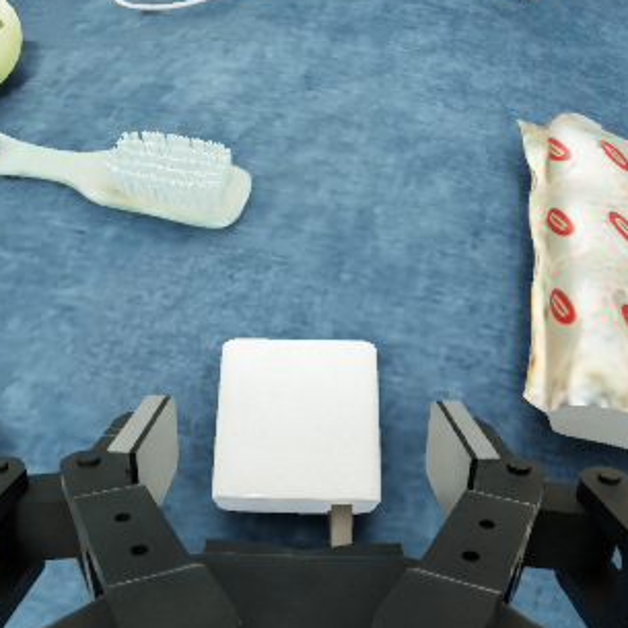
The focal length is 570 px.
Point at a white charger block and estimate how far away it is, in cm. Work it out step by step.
Position in the image: (268, 392)
Opposite edges: (296, 340), (296, 512)
Apparent size = 512 - 340 = 172 px
Physical size ≈ 5.4 cm
Depth = focal length × physical size / apparent size = 570 × 5.4 / 172 = 17.9 cm
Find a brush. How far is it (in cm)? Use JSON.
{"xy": [180, 173], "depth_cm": 21.9}
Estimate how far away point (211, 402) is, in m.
0.199
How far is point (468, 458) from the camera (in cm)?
11.2
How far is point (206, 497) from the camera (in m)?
0.184
